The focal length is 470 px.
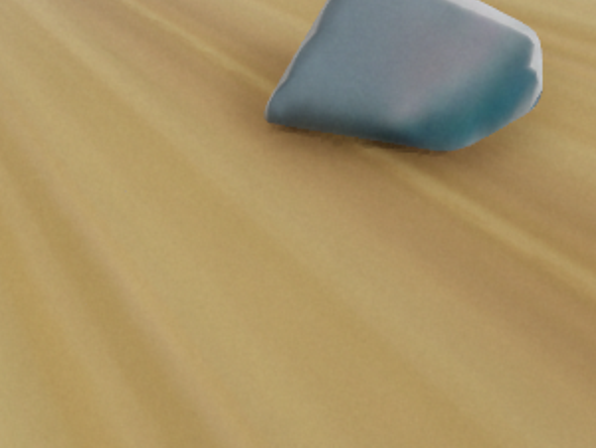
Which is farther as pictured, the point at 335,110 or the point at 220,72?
the point at 220,72

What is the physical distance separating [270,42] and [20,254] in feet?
0.258

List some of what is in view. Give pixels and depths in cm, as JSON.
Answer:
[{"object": "grey-blue scrap", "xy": [436, 72], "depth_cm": 7.7}]

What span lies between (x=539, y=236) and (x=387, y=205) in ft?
0.074

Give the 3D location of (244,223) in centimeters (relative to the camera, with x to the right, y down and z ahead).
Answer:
(-0.9, 0.0, 7.8)

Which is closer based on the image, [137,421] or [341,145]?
[137,421]

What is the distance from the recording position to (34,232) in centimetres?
7.9

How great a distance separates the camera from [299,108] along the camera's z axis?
8.6 centimetres

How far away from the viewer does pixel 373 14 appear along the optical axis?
8.0 cm

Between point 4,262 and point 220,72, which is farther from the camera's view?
point 220,72

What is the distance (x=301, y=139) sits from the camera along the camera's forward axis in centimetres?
9.2

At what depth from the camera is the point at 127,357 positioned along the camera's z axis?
62 mm

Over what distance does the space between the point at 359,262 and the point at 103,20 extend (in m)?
0.116

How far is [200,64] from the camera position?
114mm

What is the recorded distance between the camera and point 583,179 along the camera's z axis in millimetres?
81

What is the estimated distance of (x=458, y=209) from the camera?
0.078 meters

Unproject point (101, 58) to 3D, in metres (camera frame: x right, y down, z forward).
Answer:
(-0.053, -0.044, 0.120)

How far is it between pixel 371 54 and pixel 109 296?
58 mm
